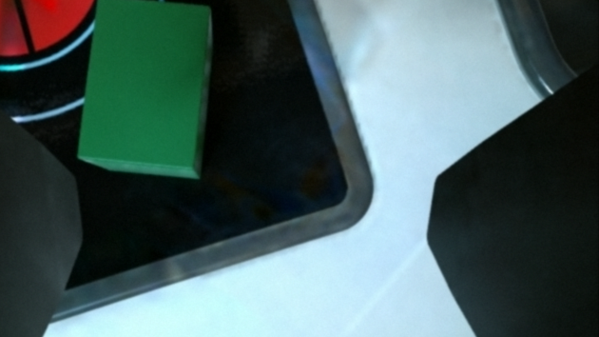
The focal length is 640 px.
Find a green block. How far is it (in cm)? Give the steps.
Pixel: (143, 124)
Edges: (138, 173), (156, 0)
Size in the image = sqrt((156 - 138)**2 + (173 - 0)**2) = 174 px
True size ~ 4.1 cm
Distance = focal length * true size / size in the image = 640 * 4.1 / 174 = 15.1 cm
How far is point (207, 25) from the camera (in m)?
0.146
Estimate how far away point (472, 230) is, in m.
0.082
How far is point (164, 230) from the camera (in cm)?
17.8
